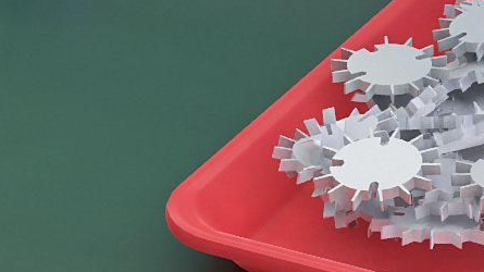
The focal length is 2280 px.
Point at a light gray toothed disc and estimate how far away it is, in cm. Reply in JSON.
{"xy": [365, 157], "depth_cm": 82.8}
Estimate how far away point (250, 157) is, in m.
0.87
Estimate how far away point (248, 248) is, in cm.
80.3
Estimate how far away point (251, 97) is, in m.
0.96
